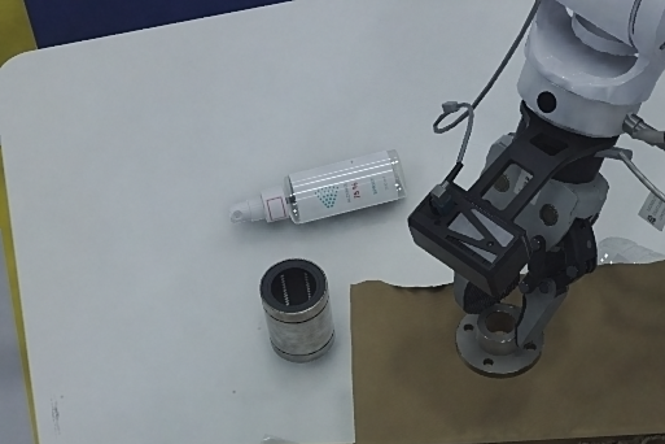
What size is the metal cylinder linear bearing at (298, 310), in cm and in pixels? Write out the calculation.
Physical size ≈ 8.5 cm
Opposite edges: (287, 258), (309, 362)
Apparent size = √((309 − 287)² + (362 − 258)²) = 106 px
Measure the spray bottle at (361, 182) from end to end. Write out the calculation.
Physical size ≈ 9.5 cm
Opposite edges: (286, 201), (402, 172)
Apparent size = √((402 − 286)² + (201 − 172)²) = 120 px
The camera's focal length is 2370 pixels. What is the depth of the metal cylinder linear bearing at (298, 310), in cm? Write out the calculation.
Depth = focal length × physical size / apparent size = 2370 × 8.5 / 106 = 190.0 cm
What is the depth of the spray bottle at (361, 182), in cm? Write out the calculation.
Depth = focal length × physical size / apparent size = 2370 × 9.5 / 120 = 187.6 cm
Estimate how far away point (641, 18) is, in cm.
136.1
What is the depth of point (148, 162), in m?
1.951
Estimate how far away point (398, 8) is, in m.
2.025
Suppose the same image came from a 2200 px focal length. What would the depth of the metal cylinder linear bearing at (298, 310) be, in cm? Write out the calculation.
Depth = focal length × physical size / apparent size = 2200 × 8.5 / 106 = 176.4 cm
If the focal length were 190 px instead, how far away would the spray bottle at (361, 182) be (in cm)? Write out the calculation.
Depth = focal length × physical size / apparent size = 190 × 9.5 / 120 = 15.0 cm
